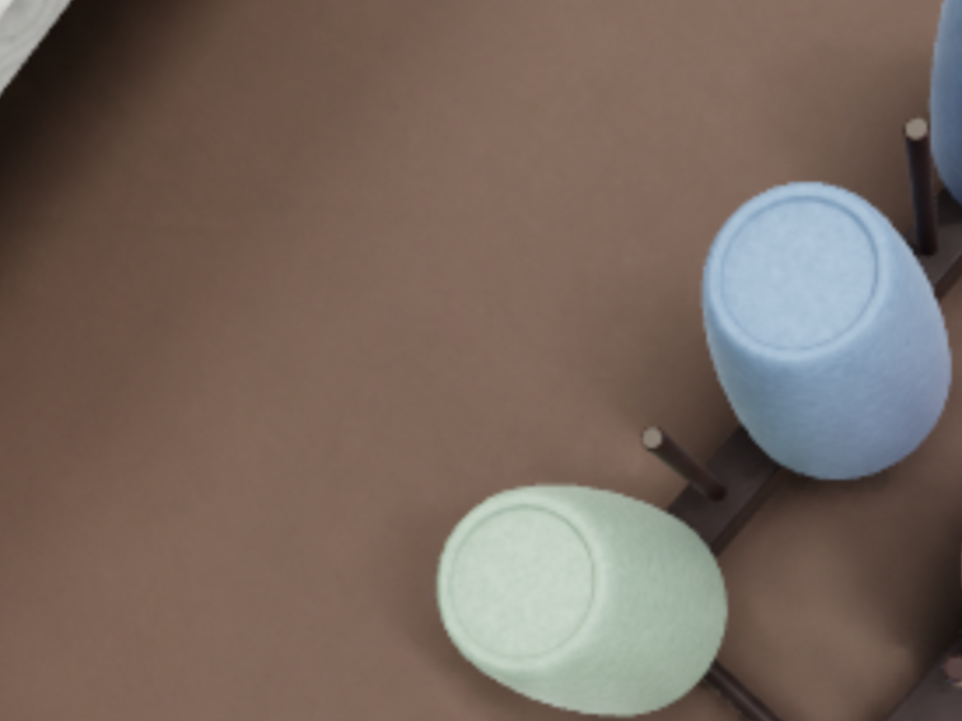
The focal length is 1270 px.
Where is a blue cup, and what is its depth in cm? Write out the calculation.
Position in the image: (792, 267)
Edge pixels: (717, 376), (930, 285)
Apparent size = sqrt((930 - 717)^2 + (376 - 285)^2) = 232 px
Actual size ≈ 6.8 cm
Depth = focal length * actual size / apparent size = 1270 * 6.8 / 232 = 37.2 cm
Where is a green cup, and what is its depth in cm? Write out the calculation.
Position in the image: (631, 614)
Edge pixels: (546, 703), (616, 494)
Apparent size = sqrt((616 - 546)^2 + (703 - 494)^2) = 220 px
Actual size ≈ 6.7 cm
Depth = focal length * actual size / apparent size = 1270 * 6.7 / 220 = 38.7 cm
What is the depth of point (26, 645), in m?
0.557
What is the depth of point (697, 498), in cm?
46.4
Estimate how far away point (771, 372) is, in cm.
35.4
